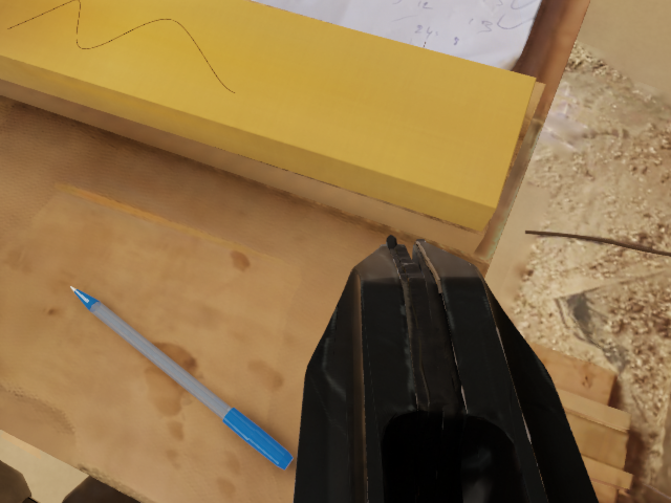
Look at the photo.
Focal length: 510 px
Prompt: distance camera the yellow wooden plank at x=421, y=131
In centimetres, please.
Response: About 22.7 centimetres

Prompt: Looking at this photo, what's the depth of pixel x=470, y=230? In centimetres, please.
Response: About 24.4 centimetres

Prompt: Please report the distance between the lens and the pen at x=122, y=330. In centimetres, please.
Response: About 26.3 centimetres

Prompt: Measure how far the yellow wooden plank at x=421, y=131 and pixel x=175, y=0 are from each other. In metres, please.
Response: About 0.143 metres

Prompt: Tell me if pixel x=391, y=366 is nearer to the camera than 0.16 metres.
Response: Yes

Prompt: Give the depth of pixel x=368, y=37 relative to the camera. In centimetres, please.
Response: About 24.4 centimetres

